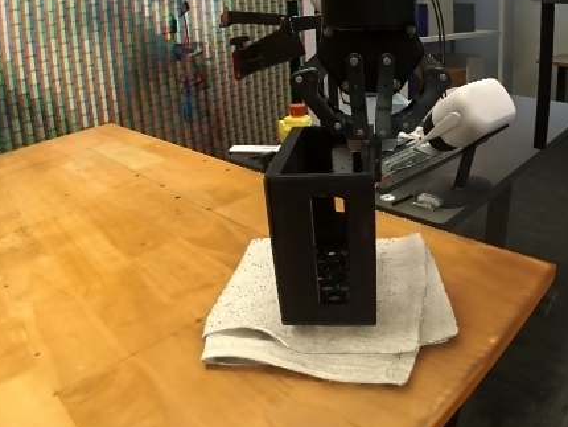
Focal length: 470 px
In three-dimensional space, how far apart are the spot at pixel (308, 401) and the headset @ (473, 103)? Round it.

Roughly 0.54 m.

From this vantage point, how far off is the spot at pixel (197, 160)? Round it.

Close to 0.89 m.

What's the z-distance of the black open-top container @ (303, 159) from the camera? Round it.

It's about 0.44 m away.

Distance of the headset @ (473, 103) from the lens? Round it.

Its depth is about 0.68 m.

how far the black open-top container @ (303, 159) from the spot at pixel (433, 189)
Round it.

approx 0.48 m

Out of the spot at pixel (373, 213) and the spot at pixel (175, 228), which one is the farther away?

The spot at pixel (175, 228) is more distant.

Tell me if the spot at pixel (433, 189) is nearer to the camera than 2 m.

yep

